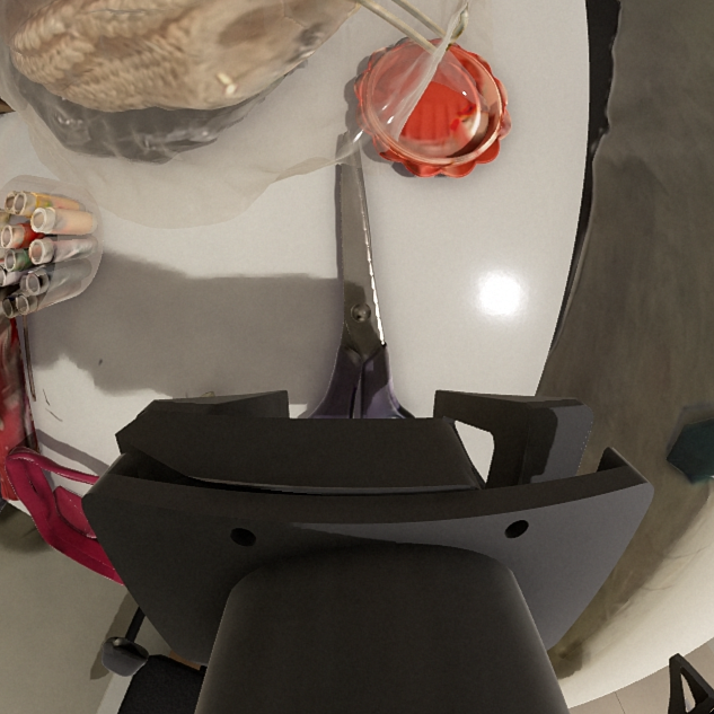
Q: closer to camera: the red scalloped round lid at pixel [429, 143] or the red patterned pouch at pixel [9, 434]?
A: the red scalloped round lid
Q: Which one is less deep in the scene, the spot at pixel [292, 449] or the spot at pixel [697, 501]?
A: the spot at pixel [292, 449]
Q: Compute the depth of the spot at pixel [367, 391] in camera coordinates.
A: about 18.8cm
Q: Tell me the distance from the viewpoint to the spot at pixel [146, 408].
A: about 6.9cm
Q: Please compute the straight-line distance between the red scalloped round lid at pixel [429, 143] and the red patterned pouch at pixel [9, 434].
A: about 35.9cm
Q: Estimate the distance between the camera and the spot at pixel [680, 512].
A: about 27.2cm
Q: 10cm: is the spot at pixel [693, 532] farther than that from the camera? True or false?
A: true
